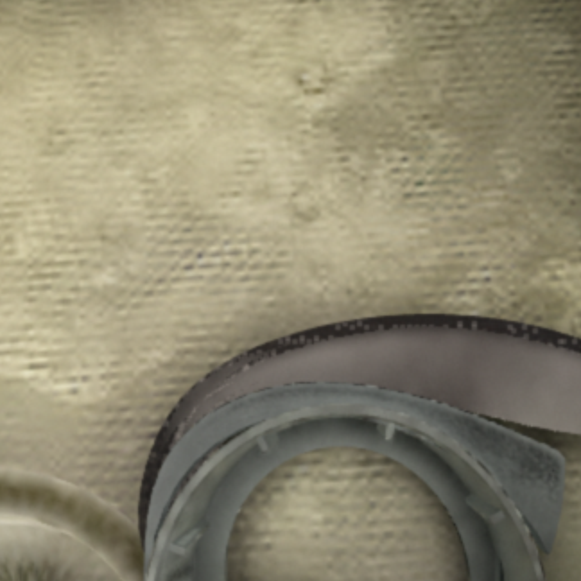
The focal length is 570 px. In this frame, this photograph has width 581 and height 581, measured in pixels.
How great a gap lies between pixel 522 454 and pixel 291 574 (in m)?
0.052

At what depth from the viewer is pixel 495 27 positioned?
0.130 meters

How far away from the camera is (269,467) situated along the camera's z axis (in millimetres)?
109

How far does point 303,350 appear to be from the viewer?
0.096 metres

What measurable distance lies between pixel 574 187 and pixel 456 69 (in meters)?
0.038

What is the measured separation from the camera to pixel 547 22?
0.426ft

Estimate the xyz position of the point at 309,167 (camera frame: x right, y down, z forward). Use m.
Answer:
(0.005, -0.027, 0.127)

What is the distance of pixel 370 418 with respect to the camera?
9.2 cm

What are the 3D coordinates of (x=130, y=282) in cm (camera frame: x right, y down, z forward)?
(-3.4, -0.2, 12.5)

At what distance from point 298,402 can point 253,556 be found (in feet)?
0.132

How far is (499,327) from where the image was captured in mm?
94

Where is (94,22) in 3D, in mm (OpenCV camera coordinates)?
(-45, -62, 136)

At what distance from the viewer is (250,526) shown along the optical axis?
0.113 meters

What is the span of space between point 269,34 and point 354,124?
2.9 cm

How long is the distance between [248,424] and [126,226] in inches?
2.25

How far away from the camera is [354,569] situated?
110 mm

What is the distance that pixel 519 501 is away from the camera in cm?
9.0

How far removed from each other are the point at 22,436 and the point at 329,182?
0.274ft
